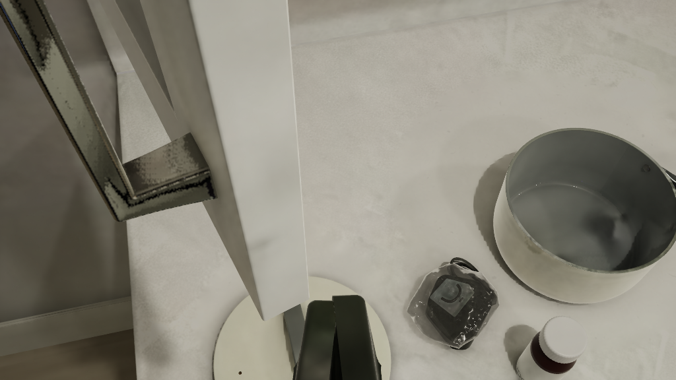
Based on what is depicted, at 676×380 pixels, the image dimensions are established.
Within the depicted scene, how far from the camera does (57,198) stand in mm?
1260

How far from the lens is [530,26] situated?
3.516 feet

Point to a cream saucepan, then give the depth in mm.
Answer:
(572, 229), 859 mm

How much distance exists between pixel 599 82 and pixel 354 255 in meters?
0.478

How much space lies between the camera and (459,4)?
1054 mm

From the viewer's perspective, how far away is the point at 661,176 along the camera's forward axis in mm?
787

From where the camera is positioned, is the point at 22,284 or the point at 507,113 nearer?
the point at 507,113

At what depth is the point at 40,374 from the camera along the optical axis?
171.2 centimetres

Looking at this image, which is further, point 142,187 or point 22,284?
point 22,284

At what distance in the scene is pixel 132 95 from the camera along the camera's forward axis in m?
0.988

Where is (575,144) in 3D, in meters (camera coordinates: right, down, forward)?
(0.303, -0.058, 0.840)

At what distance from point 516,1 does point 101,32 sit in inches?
25.55

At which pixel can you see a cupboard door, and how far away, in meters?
[217,119], 0.141 meters

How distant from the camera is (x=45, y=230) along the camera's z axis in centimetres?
133.6

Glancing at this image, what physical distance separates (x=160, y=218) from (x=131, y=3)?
65.6 cm

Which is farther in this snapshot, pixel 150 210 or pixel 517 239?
pixel 517 239

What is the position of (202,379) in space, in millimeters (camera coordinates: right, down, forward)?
(-155, 217, 756)

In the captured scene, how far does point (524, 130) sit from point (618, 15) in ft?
1.009

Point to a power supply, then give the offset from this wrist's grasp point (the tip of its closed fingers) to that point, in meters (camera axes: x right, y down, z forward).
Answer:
(468, 309), offset (0.147, 0.100, 0.584)

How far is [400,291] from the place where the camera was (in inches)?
32.14
